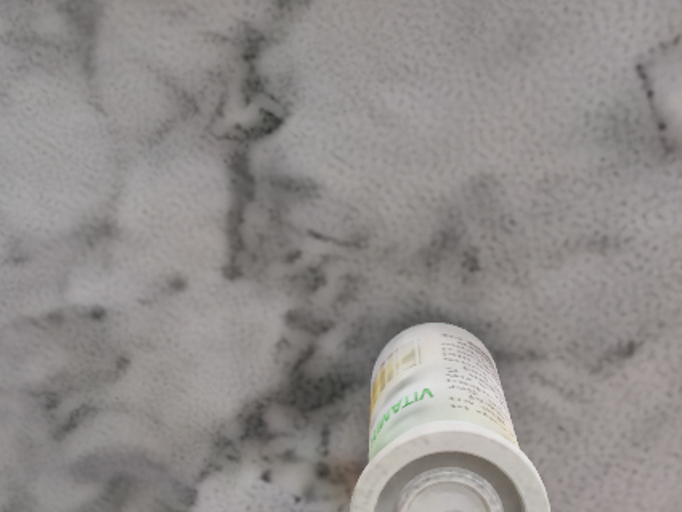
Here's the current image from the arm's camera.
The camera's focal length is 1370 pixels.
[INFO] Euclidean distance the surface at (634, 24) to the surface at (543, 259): 5.4 cm
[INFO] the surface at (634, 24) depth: 29.6 cm
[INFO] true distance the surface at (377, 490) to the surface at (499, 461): 2.1 cm
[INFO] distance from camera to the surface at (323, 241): 30.8 cm
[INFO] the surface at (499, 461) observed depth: 22.8 cm
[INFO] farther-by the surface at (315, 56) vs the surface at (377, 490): 7.0 cm
